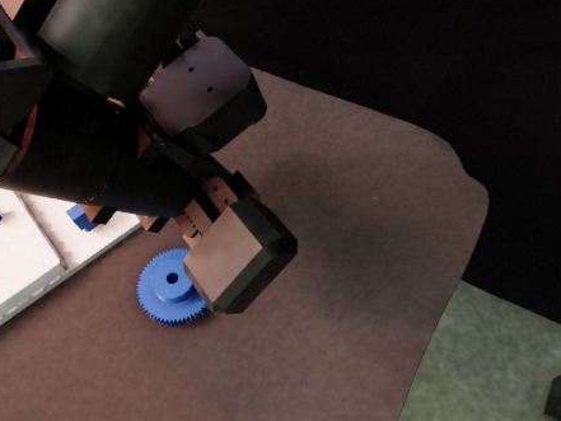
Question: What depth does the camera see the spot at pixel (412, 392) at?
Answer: Looks like 1126 mm.

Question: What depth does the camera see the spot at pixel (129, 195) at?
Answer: Looks like 249 mm.

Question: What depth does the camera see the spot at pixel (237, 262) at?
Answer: Looks like 256 mm.

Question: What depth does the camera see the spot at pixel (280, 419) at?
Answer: Looks like 319 mm.

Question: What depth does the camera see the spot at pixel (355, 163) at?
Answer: Looks like 427 mm.

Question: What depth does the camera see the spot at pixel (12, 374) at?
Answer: Looks like 346 mm.

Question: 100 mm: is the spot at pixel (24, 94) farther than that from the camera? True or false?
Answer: True.

